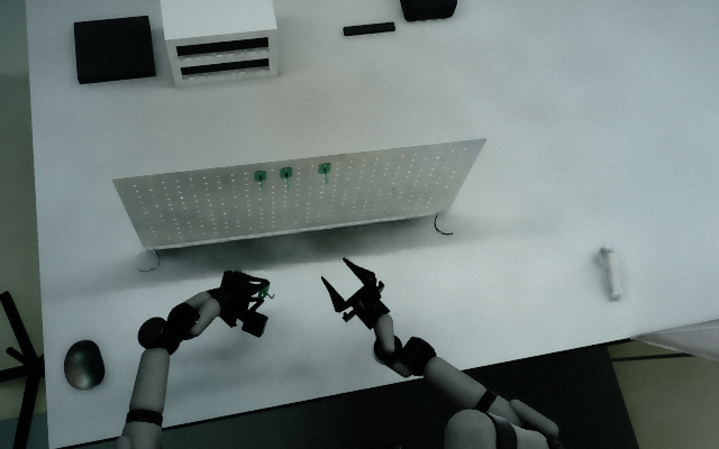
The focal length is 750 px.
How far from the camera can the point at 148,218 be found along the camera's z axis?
156.0cm

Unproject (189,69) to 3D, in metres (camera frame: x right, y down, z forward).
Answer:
(-0.418, -0.382, 1.847)

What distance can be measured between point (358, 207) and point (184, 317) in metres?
0.475

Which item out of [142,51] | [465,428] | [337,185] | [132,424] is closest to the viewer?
[465,428]

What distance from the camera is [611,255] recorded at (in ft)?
5.781

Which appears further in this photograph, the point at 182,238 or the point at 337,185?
the point at 182,238

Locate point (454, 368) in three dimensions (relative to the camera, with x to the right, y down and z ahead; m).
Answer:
(0.187, 0.284, 1.479)

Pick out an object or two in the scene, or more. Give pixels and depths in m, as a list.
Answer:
- black book (133,39): 1.895 m
- white pegboard (145,183): 1.412 m
- grey pointed sheet (699,333): 1.702 m
- small whitish cylinder (607,258): 1.769 m

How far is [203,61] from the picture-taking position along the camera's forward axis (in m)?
1.804

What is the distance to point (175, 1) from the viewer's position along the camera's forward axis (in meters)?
1.744

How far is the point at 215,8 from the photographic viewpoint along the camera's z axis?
5.735 feet

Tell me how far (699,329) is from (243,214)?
3.463ft

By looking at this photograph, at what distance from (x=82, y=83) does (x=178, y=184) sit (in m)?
0.603

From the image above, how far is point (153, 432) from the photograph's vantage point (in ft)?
4.337

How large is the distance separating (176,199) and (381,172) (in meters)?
0.416

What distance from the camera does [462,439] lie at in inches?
45.93

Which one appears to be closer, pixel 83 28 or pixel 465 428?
pixel 465 428

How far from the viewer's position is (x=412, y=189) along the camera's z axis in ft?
5.445
